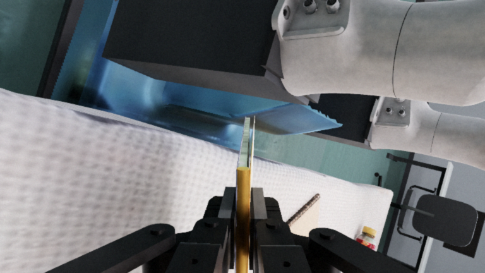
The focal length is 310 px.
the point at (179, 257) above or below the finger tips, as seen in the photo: below
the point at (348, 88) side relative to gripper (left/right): right
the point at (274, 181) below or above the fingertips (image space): above
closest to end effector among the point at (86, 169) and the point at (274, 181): the point at (86, 169)
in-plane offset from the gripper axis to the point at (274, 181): right by 1.6 inches and down by 3.9 inches
